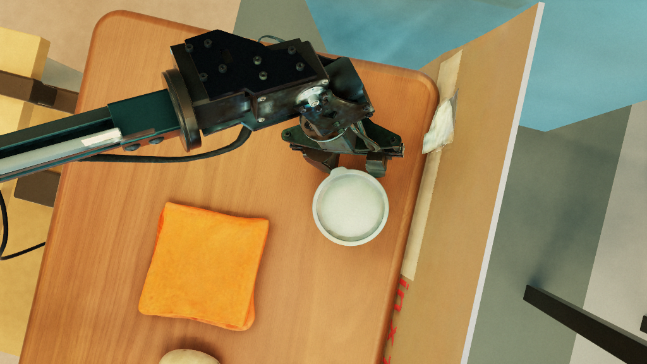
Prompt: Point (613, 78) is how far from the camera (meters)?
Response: 0.736 m

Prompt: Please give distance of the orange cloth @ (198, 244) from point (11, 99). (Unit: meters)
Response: 0.242 m

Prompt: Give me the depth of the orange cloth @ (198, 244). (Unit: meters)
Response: 0.516 m

